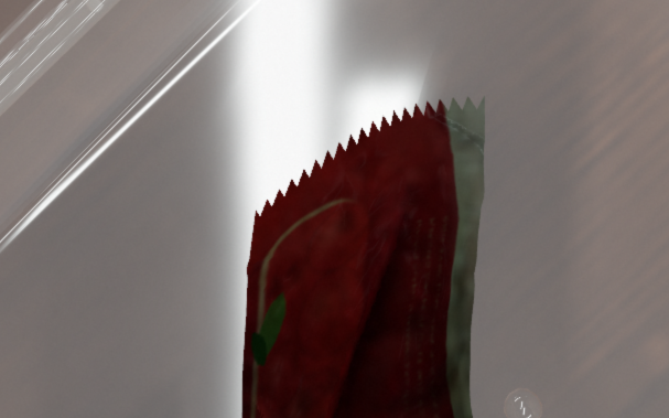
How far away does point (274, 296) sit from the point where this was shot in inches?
Around 4.2in
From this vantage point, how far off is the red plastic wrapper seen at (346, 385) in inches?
Around 4.3in
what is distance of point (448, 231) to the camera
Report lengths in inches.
Around 4.1in
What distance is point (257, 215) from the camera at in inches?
Around 4.2in
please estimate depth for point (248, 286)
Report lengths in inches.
Around 4.1in
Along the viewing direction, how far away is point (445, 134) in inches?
Around 4.1in
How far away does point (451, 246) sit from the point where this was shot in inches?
Around 4.1in
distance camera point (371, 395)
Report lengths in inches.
Around 4.3in
